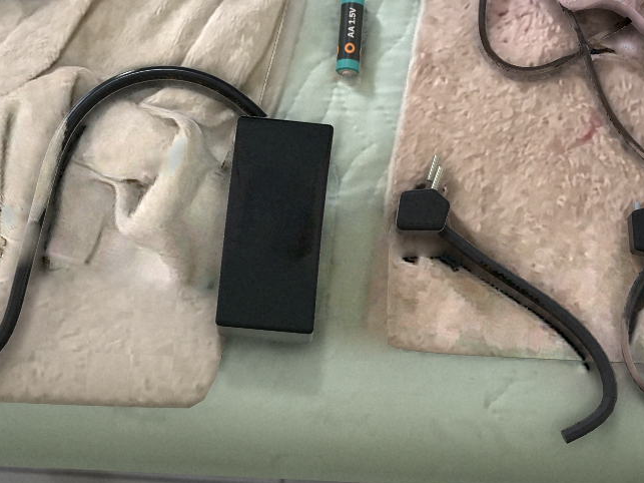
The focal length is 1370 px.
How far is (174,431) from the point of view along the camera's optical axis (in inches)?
30.72

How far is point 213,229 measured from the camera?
2.590 ft

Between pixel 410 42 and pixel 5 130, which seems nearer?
pixel 5 130

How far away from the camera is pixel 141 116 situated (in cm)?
77.9

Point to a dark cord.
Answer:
(546, 66)

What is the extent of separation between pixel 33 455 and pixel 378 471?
0.202m

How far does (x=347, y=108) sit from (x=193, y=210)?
11.0cm

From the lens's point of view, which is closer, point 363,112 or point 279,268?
point 279,268

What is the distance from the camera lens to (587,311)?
0.783 metres

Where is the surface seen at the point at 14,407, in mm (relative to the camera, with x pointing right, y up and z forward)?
(-174, -94, 774)

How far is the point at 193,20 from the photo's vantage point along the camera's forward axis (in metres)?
0.811

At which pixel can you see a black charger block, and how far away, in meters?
(255,263), 0.753 meters

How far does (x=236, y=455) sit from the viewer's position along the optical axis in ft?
2.601

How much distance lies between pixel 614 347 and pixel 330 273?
6.61 inches

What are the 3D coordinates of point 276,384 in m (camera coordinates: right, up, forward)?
(-0.025, -0.081, 0.774)

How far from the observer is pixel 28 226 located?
0.767 m

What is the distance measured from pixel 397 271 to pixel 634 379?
5.79 inches

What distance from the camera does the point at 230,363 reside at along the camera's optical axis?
0.775 m
